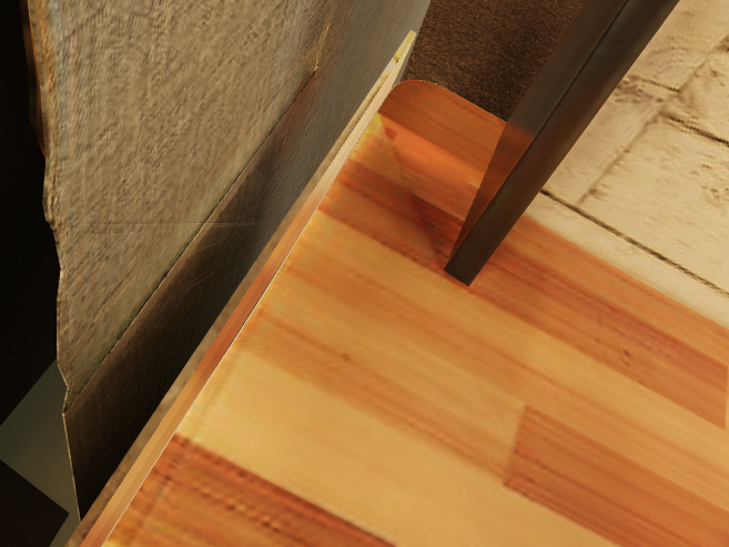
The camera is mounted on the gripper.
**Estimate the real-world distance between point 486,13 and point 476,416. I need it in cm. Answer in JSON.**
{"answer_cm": 124.7}

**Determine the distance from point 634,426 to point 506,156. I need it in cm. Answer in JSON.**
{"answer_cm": 9.8}

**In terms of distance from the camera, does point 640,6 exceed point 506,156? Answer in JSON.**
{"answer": false}

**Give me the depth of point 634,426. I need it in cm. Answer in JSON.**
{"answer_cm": 23.3}

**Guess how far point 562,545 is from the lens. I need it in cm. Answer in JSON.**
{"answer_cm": 20.1}

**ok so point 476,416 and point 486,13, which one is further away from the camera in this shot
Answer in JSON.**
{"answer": "point 486,13"}

